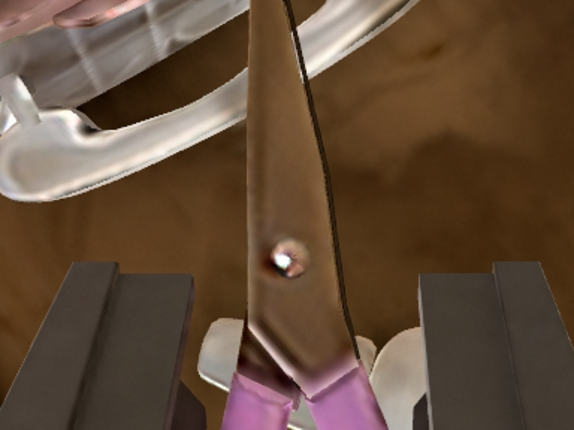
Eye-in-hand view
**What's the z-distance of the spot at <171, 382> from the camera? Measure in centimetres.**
9.9 centimetres

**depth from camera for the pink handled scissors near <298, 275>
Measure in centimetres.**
12.2 centimetres

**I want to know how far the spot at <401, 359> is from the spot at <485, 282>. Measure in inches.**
3.3 inches

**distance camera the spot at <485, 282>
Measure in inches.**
4.3 inches

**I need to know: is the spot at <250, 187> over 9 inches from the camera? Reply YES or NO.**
NO

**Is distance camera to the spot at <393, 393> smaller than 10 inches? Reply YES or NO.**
YES

